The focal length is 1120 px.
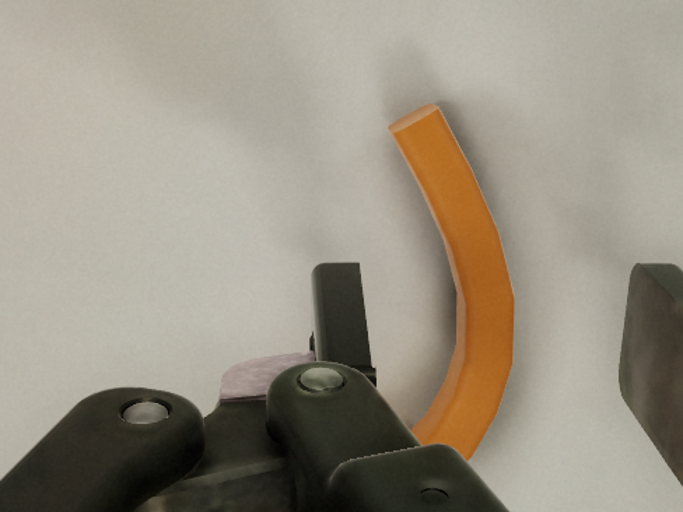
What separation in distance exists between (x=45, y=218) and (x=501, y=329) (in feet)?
0.248

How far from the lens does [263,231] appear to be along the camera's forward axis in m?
0.183

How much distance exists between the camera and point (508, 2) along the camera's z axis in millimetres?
178

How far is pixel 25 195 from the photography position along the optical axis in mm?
180

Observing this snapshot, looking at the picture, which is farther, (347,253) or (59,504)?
(347,253)

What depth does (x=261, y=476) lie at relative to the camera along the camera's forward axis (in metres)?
0.116

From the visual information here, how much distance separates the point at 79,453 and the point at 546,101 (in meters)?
0.105

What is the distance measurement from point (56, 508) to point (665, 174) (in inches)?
4.84

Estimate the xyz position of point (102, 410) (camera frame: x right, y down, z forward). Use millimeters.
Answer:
(-25, 16, 115)

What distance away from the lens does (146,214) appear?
18.2 cm

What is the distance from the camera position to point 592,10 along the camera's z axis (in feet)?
0.588

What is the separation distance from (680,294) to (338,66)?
0.209ft

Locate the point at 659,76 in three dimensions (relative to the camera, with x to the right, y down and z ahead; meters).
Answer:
(0.051, -0.029, 0.182)

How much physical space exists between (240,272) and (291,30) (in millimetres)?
40

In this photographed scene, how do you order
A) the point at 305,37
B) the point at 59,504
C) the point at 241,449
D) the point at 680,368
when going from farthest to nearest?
the point at 305,37 → the point at 680,368 → the point at 241,449 → the point at 59,504

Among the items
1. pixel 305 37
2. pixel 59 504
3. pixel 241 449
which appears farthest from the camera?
pixel 305 37

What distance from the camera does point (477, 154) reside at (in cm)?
18.3

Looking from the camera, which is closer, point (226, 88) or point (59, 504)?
point (59, 504)

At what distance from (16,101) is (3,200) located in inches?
0.64

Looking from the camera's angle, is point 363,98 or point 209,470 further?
point 363,98

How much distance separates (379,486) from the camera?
3.76 inches

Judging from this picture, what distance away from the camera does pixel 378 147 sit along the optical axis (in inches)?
7.15

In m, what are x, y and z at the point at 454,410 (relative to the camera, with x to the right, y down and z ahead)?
(0.018, 0.025, 0.180)
